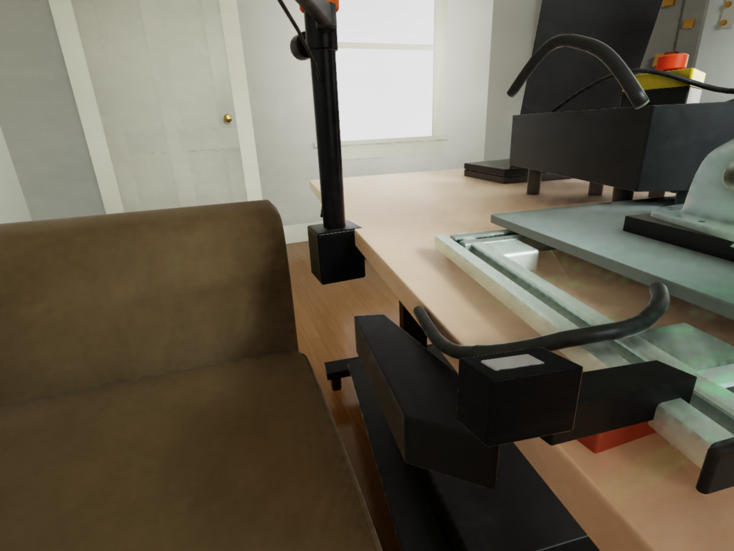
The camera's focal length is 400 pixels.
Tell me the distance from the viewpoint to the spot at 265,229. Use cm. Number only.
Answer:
77
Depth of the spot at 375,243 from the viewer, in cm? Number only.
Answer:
50
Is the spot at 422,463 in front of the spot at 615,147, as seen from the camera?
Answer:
Yep.
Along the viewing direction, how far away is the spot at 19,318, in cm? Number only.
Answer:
66
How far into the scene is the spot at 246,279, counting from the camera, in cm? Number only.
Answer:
76
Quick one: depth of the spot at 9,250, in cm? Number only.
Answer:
65
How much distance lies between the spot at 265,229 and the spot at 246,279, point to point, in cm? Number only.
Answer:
10
